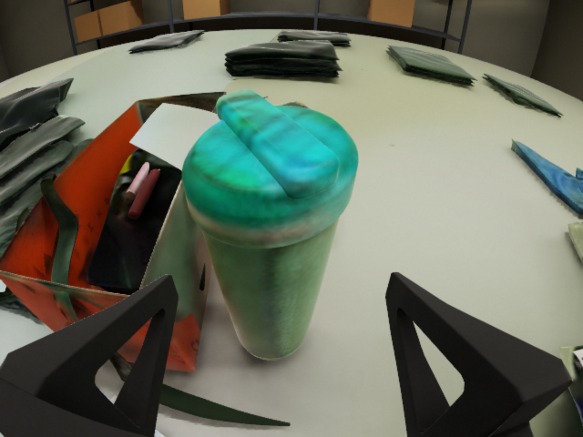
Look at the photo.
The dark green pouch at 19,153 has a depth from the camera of 452 millimetres.
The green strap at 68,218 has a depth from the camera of 177 millimetres.
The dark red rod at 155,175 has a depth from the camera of 294 millimetres.
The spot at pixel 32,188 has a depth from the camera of 356 millimetres.
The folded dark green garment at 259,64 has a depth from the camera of 715 millimetres.
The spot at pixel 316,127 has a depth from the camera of 131 millimetres.
